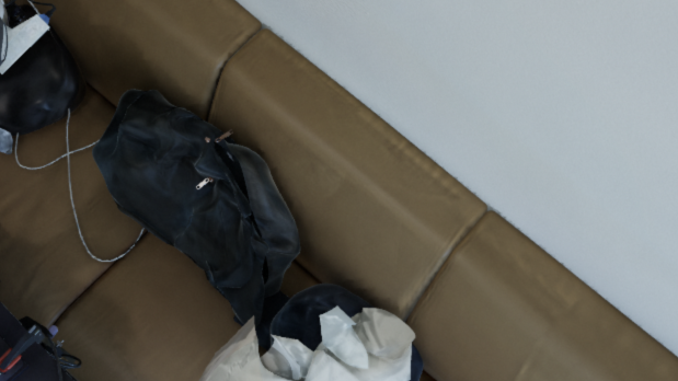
Q1. distance from camera to the spot at (410, 331)?
A) 1.0 m
B) 2.1 m
A1. B

Q2. Estimate the camera's range to the black backpack at (146, 154).
A) 3.8 m
B) 2.1 m
A2. B

Q3. Which has the larger distance to the camera, the spot at (217, 315) or the spot at (651, 251)?
A) the spot at (651, 251)
B) the spot at (217, 315)
A3. B

Q4. Give me the range from the camera to the spot at (217, 238).
A) 2.2 m
B) 1.1 m
A4. A

Q5. Give the 3D distance separating the spot at (217, 315) and the black backpack at (146, 154).
A) 0.7 m
B) 1.2 m
C) 0.4 m
D) 0.2 m
A5. C

Q6. How far does the spot at (206, 315) lie from the point of view of this shot?
A) 4.9 m
B) 2.3 m
A6. B

Q7. Next, the distance between the spot at (217, 238) and the spot at (410, 331).
A) 0.2 m
B) 0.9 m
C) 0.5 m
A7. C

